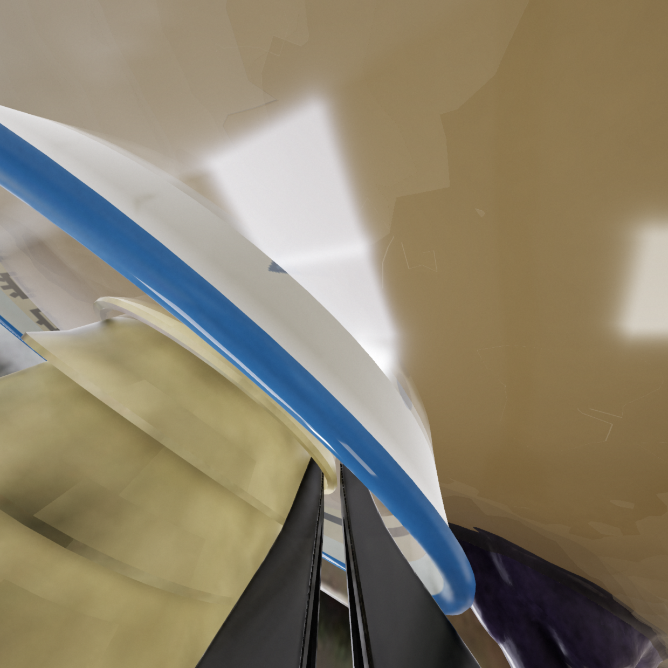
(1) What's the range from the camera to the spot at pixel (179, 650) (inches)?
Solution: 2
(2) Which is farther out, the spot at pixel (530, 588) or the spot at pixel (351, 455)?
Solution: spot at pixel (530, 588)
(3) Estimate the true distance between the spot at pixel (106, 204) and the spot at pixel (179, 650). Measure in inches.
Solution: 3
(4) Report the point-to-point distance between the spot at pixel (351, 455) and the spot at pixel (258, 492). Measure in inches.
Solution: 2
